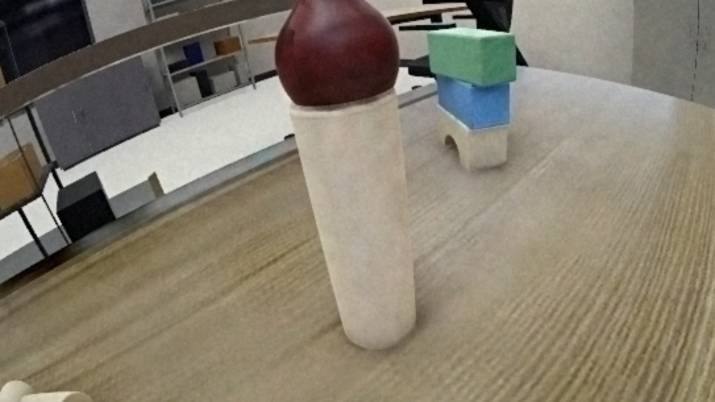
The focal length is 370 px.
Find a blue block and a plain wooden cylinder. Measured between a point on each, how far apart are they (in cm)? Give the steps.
Blue block: at (482, 99), depth ≈ 20.4 cm
Plain wooden cylinder: at (349, 222), depth ≈ 10.0 cm
Gap across the image ≈ 10.7 cm
Depth gap = 20.4 − 10.0 = 10.4 cm
Straight-line distance = √(gap across the image² + depth gap²) = √(10.7² + 10.4²) = 14.9 cm
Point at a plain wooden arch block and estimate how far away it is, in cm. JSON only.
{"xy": [491, 144], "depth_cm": 22.2}
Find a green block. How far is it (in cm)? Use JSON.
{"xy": [491, 50], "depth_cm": 18.4}
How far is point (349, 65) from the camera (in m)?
0.076
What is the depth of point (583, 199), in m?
0.182
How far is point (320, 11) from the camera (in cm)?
7.5
